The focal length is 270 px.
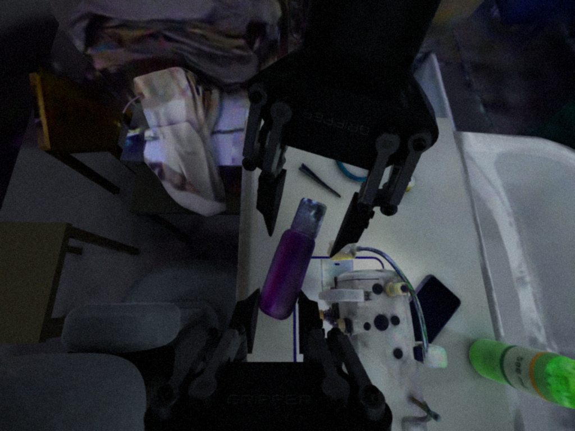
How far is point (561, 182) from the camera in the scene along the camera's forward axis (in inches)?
27.67

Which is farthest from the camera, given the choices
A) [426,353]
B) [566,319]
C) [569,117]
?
[569,117]

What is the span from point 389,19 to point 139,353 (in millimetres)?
461

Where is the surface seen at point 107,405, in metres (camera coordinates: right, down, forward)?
(-0.146, 0.155, 0.219)

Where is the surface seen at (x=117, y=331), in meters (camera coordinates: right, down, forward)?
(-0.204, 0.140, 0.325)

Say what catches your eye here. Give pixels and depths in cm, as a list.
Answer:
- small purple stick [277,296]: 20.3 cm
- pale yellow cylindrical peg [397,289]: 29.6 cm
- white rounded block [432,356]: 29.7 cm
- green plastic bottle [505,361]: 43.5 cm

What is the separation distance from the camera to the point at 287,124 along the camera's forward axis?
139 mm

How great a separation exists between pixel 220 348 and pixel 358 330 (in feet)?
0.770

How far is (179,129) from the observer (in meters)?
0.859

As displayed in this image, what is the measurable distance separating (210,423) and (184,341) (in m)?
0.453

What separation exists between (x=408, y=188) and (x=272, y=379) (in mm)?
564

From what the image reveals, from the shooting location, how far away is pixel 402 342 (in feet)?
1.023

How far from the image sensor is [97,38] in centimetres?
88.9

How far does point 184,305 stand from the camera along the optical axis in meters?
0.916

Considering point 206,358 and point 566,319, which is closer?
point 206,358

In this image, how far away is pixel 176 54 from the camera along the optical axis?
3.067 feet

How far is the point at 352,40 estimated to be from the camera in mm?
97

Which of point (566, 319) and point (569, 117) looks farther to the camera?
point (569, 117)
